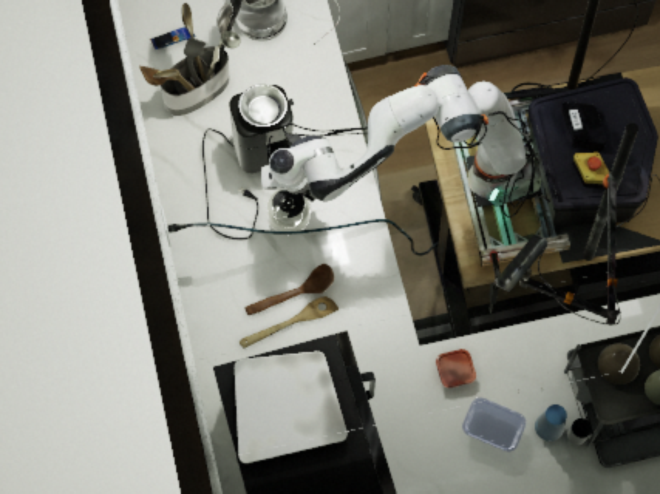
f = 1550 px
the black box near x=575, y=122 depth from viewpoint	4.60 m
greater camera distance (pixel x=566, y=182, the tray near x=277, y=405)	Pixel x=566, y=182
closest between pixel x=195, y=446 and pixel x=656, y=385	Pixel x=656, y=385
the light wooden spatula near x=308, y=314 depth	4.44 m
